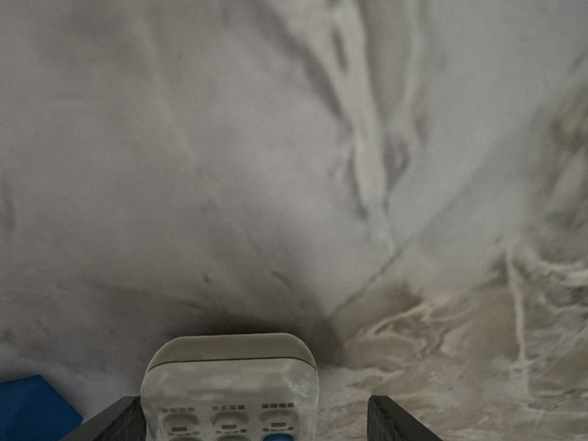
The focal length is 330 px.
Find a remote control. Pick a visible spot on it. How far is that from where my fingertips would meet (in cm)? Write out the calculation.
Where the fingertips would meet: at (256, 413), depth ≈ 10.0 cm
Remote control: at (207, 399), depth ≈ 8.1 cm
Forward = object depth - fingertip depth = 8.1 - 10.0 = -1.9 cm
Right of the fingertips ≈ -1.1 cm
Down from the fingertips ≈ -1.8 cm
Distance = √(forward² + right² + down²) = √((-1.9)² + (-1.1)² + (-1.8)²) = 2.8 cm
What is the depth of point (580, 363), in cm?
11.8
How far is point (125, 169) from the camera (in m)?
0.078
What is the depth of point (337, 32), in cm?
6.6
